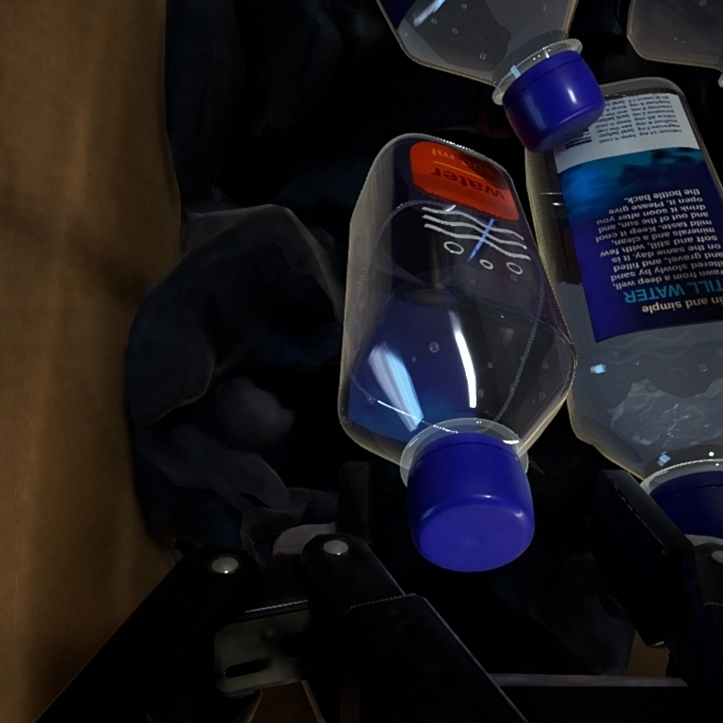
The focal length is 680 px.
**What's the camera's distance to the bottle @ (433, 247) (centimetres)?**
20.1 centimetres.

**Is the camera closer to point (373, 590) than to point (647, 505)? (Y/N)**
Y.

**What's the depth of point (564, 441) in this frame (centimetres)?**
23.6 centimetres.

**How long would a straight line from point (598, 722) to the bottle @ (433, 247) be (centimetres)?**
14.1 centimetres.

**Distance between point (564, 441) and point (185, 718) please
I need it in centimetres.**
17.2 centimetres.

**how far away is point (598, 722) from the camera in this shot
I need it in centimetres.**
8.4 centimetres.

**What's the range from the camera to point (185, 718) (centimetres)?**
9.3 centimetres.

